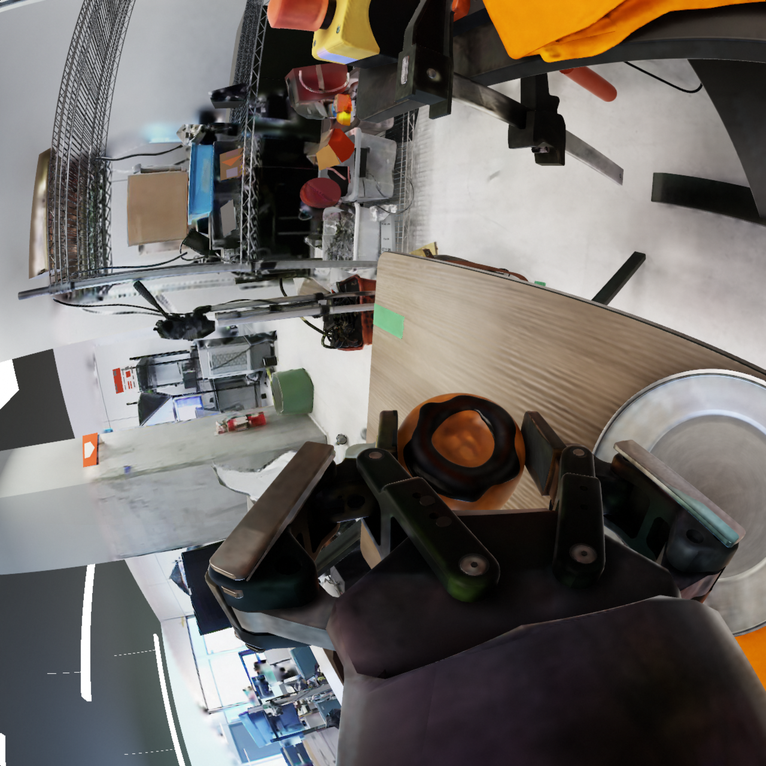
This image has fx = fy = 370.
In the camera on the hand, the black orange clamp at <435, 24> is how much up or down from the gripper center line? I need it in centimeters. A rough figure will do. Reply in plain English.
=> Shift 22 centimeters up to line up.
how far in front of the tool tip is the black orange clamp at <435, 24>, along the approach
I need it in centimeters. A rough figure will do. Reply in plain English.
=> 4 centimeters in the pointing direction.
